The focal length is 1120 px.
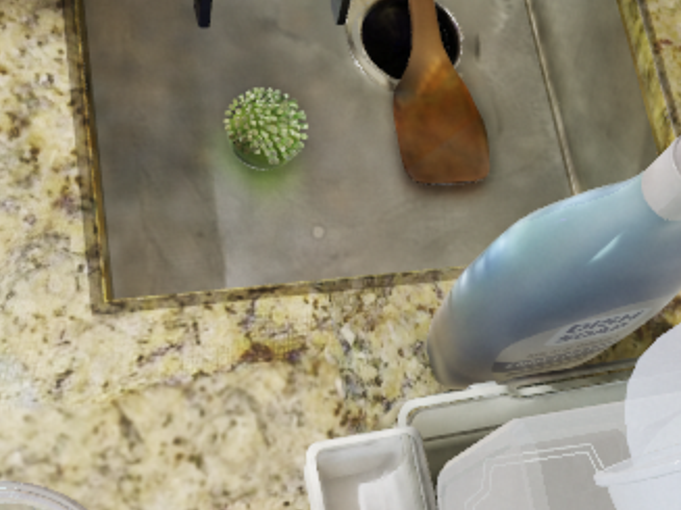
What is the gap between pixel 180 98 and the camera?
0.891m

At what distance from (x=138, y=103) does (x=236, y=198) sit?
0.106 metres

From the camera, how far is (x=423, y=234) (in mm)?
891

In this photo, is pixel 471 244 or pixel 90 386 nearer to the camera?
pixel 90 386

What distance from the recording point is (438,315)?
2.090 feet

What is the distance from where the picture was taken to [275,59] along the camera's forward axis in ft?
3.028

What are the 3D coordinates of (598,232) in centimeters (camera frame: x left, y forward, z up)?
(-11.6, 49.4, 1.0)

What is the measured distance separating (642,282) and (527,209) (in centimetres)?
40.0

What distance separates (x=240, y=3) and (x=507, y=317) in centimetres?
48.0

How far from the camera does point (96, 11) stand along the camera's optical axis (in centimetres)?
90.2

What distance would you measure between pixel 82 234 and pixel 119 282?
0.520 ft

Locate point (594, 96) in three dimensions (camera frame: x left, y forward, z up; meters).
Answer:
(-0.204, 0.885, 0.127)

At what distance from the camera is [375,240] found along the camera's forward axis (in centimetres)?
88.1

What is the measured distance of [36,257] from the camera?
0.664 meters

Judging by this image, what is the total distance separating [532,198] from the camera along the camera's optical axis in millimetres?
922

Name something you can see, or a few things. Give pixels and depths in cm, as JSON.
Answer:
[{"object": "bottle", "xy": [559, 292], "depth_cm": 51.9}, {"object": "green scrub brush", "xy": [269, 146], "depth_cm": 85.3}, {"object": "wooden spatula", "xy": [432, 92], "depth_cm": 93.3}]
